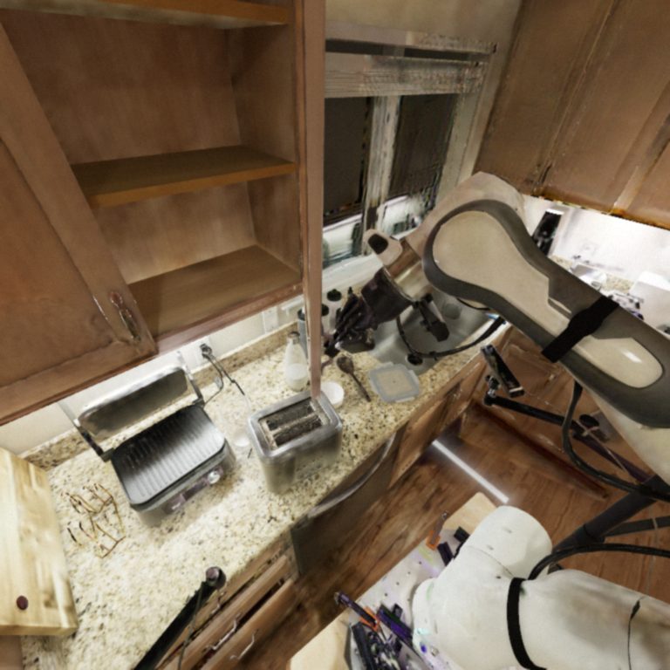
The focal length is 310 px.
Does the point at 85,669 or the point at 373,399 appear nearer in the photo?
the point at 85,669

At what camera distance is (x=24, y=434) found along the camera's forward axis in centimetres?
89.7

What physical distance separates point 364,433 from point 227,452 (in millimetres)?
463

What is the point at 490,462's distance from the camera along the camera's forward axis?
78.62 inches

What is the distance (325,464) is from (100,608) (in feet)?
2.065

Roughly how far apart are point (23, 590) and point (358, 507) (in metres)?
1.192

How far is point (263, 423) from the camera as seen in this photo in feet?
3.000

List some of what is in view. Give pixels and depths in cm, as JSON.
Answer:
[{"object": "silver toaster", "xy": [299, 457], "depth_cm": 86.7}, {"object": "sink cabinet door", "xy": [433, 420], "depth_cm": 166.4}, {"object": "plastic container lid", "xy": [393, 393], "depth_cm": 123.5}, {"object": "kitchen appliance", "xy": [141, 464], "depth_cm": 91.3}]

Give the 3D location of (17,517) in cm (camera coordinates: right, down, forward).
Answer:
(-76.5, 44.1, 74.8)

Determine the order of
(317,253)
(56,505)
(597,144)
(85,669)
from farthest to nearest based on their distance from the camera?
(597,144) → (56,505) → (85,669) → (317,253)

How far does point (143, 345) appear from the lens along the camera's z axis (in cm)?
66.6

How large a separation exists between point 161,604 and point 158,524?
7.43 inches

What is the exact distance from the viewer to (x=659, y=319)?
1.587 meters

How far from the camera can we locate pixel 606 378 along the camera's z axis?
24.0cm

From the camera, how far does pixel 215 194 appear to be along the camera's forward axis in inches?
36.07

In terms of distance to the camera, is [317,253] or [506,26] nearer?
[317,253]

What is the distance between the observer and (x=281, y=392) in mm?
1240

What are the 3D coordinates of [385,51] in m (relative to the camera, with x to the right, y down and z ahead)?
(0.184, -1.036, 1.136)
